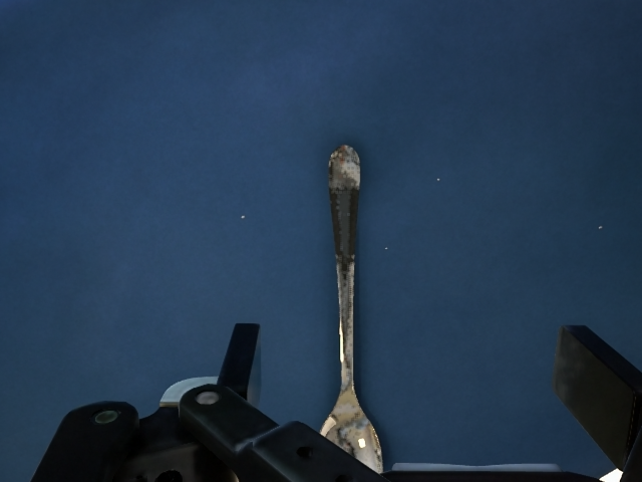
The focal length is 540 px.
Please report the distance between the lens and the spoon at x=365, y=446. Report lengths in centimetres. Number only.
26.0
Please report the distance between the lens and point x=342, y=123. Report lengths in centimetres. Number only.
22.0
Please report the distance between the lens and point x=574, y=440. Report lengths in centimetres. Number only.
26.9
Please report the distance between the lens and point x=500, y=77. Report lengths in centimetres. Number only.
21.8
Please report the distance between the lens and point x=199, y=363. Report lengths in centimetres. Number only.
24.7
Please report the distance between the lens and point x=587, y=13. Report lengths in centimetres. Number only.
21.2
